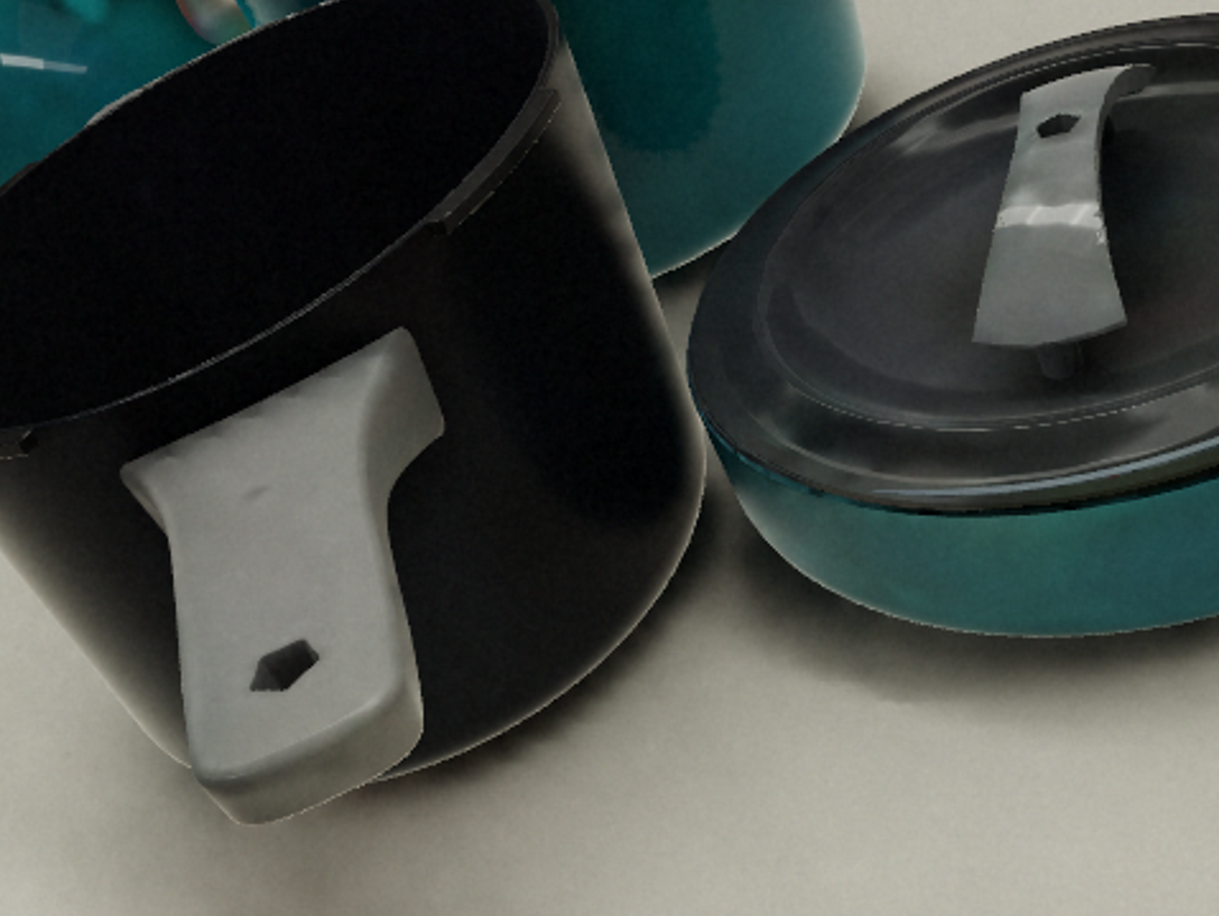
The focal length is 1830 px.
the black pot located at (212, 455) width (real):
4.0 in
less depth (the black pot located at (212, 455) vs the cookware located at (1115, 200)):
the black pot
